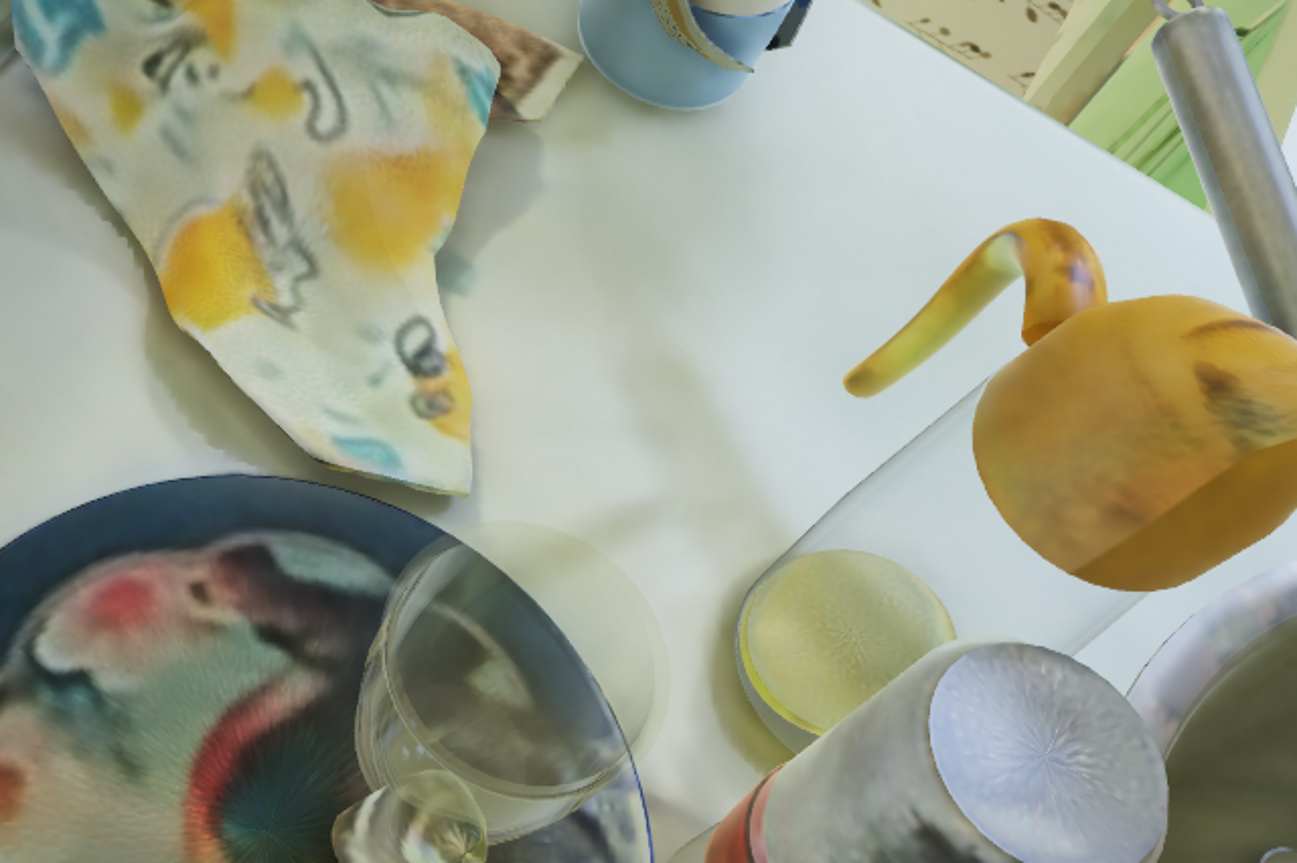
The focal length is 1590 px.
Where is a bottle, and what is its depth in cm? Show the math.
Position in the image: (1016, 748)
Edge pixels: (753, 857), (1151, 735)
Span in the image = √((1151 − 753)² + (857 − 735)²) = 416 px
Physical span ≈ 9.2 cm
Distance from the camera = focal length × physical span ÷ span in the image = 1590 × 9.2 ÷ 416 = 35.2 cm
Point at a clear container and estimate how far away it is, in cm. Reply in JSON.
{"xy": [463, 752], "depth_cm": 43.5}
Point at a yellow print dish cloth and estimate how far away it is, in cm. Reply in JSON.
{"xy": [286, 219], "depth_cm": 50.6}
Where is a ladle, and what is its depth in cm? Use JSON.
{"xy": [1281, 258], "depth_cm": 42.1}
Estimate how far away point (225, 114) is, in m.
0.50
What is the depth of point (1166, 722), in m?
0.37
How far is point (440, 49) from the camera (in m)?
0.52
